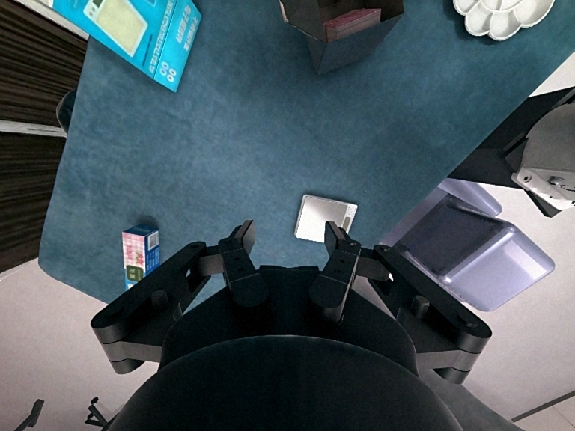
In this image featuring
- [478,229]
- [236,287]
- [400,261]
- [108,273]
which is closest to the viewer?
[236,287]

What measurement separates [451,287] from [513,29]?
0.521 m

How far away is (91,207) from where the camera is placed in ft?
1.372

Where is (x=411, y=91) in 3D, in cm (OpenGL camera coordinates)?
(23.3, 23.3, -32.4)

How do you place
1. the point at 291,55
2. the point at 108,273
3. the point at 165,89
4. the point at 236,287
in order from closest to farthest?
1. the point at 236,287
2. the point at 291,55
3. the point at 165,89
4. the point at 108,273

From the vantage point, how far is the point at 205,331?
0.186 ft

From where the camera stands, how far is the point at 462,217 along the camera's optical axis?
1.559 ft

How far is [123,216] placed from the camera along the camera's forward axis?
0.424 metres

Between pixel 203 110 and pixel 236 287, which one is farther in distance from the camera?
pixel 203 110

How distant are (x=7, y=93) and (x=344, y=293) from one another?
1.188 metres

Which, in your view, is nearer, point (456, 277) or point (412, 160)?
point (412, 160)

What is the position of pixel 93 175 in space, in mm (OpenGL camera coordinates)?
(-441, 91, -392)

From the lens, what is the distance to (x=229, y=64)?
0.317 meters

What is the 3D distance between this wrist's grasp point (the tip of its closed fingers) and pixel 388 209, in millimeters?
341

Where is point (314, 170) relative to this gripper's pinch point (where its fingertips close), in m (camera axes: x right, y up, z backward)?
(0.056, 0.113, -0.220)

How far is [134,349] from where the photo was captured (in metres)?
0.061

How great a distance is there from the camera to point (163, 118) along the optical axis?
1.146 ft

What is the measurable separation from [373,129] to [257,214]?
0.306 m

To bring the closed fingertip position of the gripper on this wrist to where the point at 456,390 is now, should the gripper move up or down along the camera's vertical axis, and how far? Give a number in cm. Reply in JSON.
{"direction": "down", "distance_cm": 22.8}

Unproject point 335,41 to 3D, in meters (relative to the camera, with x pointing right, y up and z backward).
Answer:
(0.063, 0.229, -0.227)

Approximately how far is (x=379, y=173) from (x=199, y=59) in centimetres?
41.4

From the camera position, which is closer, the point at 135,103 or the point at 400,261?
the point at 400,261

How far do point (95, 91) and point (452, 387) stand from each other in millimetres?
780

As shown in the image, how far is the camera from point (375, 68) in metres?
0.314

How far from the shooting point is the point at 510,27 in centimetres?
28.8

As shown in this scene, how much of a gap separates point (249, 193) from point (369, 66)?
0.332 metres

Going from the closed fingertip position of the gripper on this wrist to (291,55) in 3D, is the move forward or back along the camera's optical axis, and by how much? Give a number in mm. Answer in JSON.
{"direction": "forward", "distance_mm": 154}
